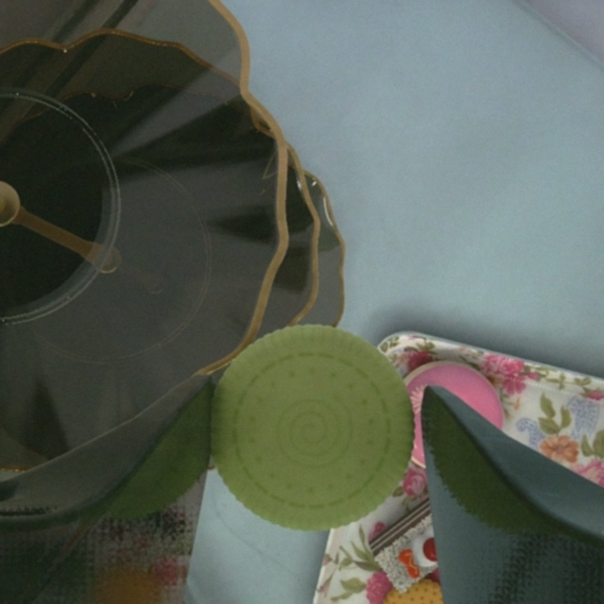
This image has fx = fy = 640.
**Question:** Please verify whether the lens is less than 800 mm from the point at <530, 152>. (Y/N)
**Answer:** Y

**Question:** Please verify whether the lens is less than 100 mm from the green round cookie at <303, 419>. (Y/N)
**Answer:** N

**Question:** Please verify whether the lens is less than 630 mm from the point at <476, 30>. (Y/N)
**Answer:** Y

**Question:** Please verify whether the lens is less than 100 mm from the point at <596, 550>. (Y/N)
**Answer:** Y

